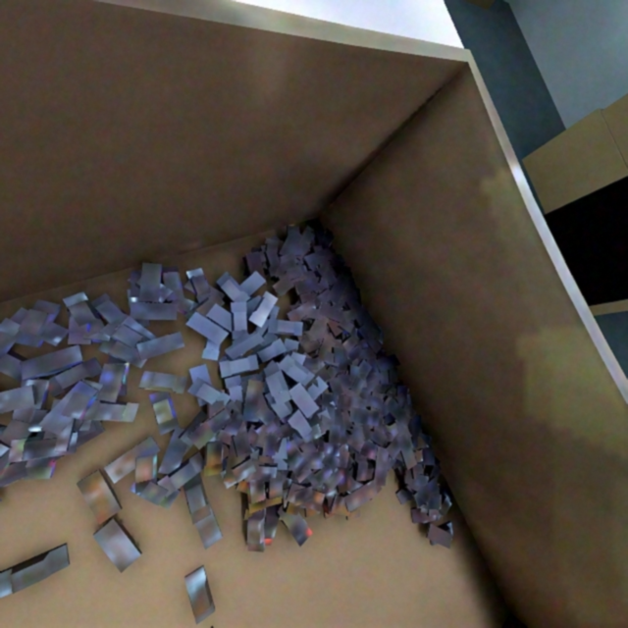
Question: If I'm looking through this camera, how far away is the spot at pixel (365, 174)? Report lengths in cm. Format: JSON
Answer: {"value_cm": 9.0}

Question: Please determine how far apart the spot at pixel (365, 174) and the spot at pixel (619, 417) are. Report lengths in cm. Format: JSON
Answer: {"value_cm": 9.2}

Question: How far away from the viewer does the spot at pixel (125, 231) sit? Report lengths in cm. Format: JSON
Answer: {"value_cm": 6.6}

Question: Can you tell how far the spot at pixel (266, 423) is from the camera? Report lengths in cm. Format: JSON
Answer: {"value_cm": 8.6}

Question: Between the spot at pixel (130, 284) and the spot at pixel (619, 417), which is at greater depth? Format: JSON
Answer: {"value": "spot at pixel (130, 284)"}

